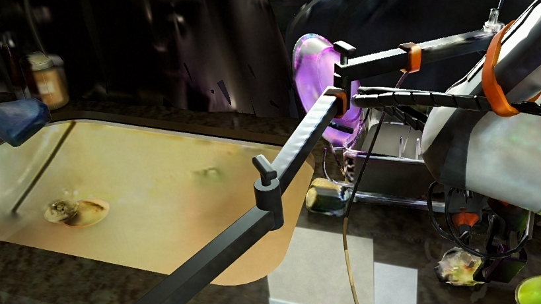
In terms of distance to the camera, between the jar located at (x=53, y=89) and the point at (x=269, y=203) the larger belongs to the jar located at (x=53, y=89).
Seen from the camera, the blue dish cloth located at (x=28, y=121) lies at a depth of 1290 millimetres.
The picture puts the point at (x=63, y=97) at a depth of 1418 millimetres.
